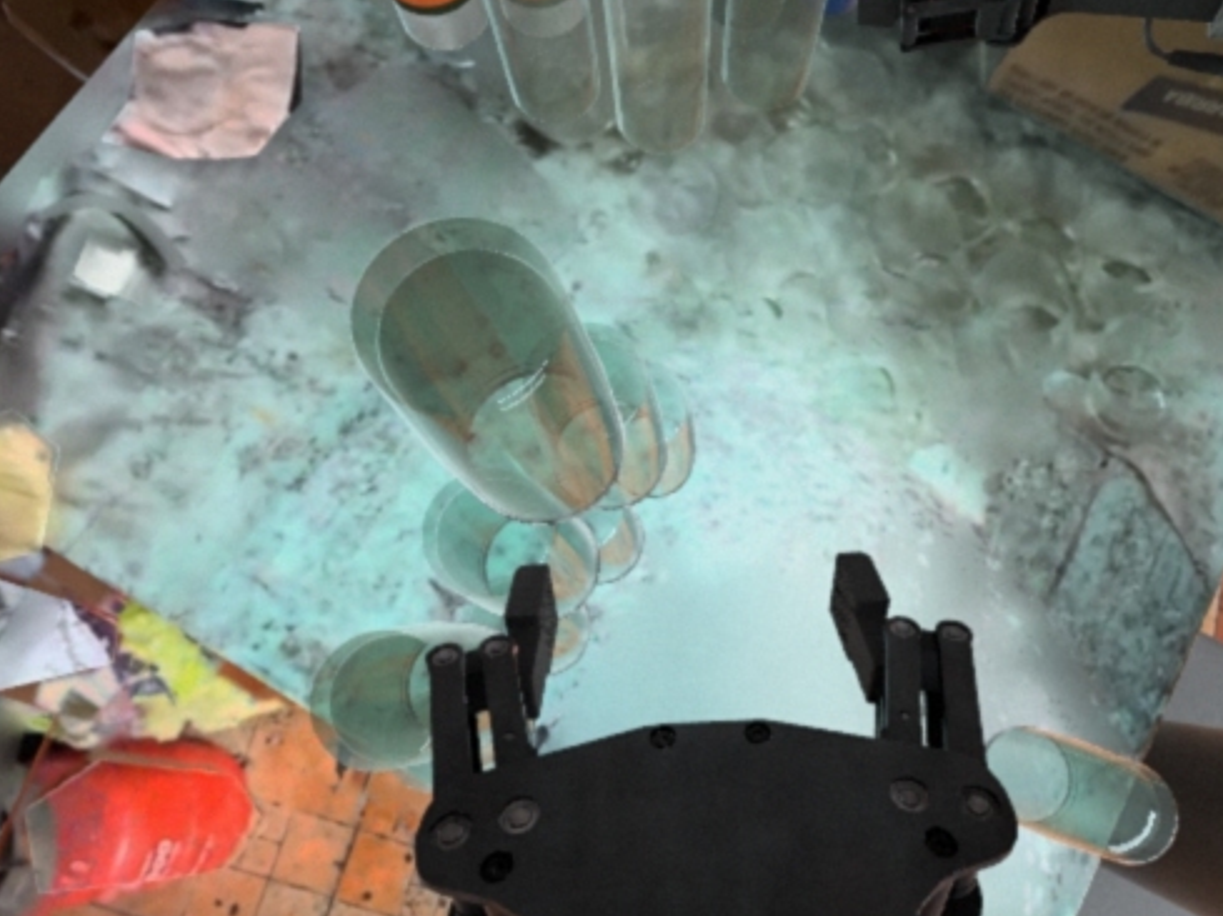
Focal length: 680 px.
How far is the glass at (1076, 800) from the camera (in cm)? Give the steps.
True span ≈ 5.8 cm
Opposite edges: (1062, 843), (1095, 746)
Span in the image = √((1095 − 1062)² + (843 − 746)²) = 102 px
Depth = focal length × true span ÷ span in the image = 680 × 5.8 ÷ 102 = 38.7 cm
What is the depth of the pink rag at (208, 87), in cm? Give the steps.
True span ≈ 12.8 cm
Opposite edges: (130, 87), (301, 87)
Span in the image = 301 − 130 = 171 px
Depth = focal length × true span ÷ span in the image = 680 × 12.8 ÷ 171 = 50.9 cm
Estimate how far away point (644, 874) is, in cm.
9.6
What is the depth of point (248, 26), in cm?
55.4
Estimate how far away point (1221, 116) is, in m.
0.470
